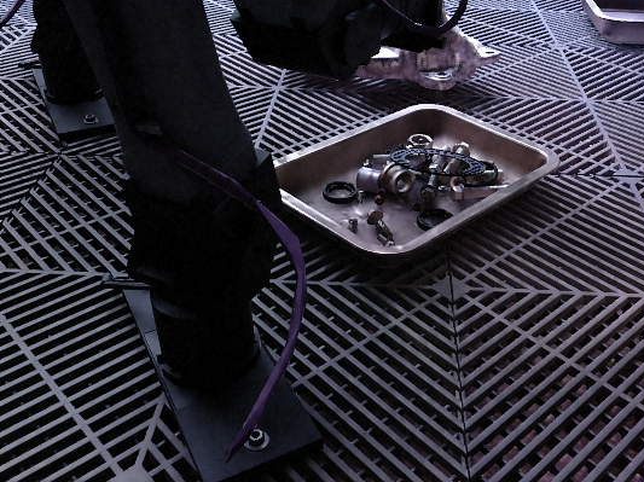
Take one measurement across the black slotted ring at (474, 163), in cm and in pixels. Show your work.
Physical size: about 9.5 cm
Edges: (389, 156), (485, 168)
Apparent size = sqrt((485 - 389)^2 + (168 - 156)^2) = 97 px
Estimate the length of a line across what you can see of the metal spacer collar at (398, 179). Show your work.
Physical size: about 3.4 cm
Edges: (382, 172), (413, 187)
Apparent size = sqrt((413 - 382)^2 + (187 - 172)^2) = 34 px
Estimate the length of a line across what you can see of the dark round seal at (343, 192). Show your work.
Physical size: about 3.3 cm
Edges: (322, 192), (357, 192)
Apparent size = 357 - 322 = 35 px
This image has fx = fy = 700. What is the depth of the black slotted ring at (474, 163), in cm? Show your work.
Depth = focal length * physical size / apparent size = 700 * 9.5 / 97 = 68.6 cm
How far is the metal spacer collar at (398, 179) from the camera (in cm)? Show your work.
Depth = focal length * physical size / apparent size = 700 * 3.4 / 34 = 70.0 cm
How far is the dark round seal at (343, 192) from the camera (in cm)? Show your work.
Depth = focal length * physical size / apparent size = 700 * 3.3 / 35 = 66.0 cm
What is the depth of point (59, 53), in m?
0.770
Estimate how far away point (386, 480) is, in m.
0.419
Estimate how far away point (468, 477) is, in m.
0.423
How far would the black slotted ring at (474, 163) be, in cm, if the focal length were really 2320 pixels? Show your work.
Depth = focal length * physical size / apparent size = 2320 * 9.5 / 97 = 227.2 cm
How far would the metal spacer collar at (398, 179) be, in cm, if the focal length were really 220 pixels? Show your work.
Depth = focal length * physical size / apparent size = 220 * 3.4 / 34 = 22.0 cm
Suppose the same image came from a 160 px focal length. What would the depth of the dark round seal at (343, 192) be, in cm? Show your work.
Depth = focal length * physical size / apparent size = 160 * 3.3 / 35 = 15.1 cm
